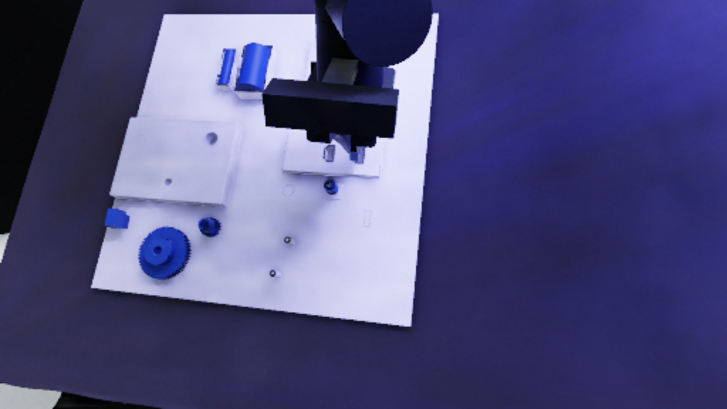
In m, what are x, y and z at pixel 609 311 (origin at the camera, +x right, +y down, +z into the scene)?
(0.247, 0.107, 0.450)

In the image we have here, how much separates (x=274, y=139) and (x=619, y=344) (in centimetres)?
43.6

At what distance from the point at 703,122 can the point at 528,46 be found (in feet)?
0.672

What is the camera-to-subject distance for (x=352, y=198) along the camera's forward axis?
0.517m

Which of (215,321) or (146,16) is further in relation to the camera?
(146,16)

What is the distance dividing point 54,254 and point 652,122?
726mm

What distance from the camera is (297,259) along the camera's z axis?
1.667 ft

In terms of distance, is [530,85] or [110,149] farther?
[110,149]

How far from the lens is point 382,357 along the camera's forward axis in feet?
1.547

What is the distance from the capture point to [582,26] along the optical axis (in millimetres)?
537

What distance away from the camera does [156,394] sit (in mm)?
498

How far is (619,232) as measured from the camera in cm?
46.8

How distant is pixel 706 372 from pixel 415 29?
421mm

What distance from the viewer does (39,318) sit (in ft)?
1.787

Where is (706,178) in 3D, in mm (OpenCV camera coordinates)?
(359, -27, 469)

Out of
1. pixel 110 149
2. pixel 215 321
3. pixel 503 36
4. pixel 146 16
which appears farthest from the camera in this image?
pixel 146 16

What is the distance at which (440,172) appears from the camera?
20.30 inches

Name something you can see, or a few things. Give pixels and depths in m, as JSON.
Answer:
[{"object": "large blue cylinder", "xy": [256, 56], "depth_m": 0.553}, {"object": "thin blue rod", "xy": [226, 73], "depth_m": 0.574}]
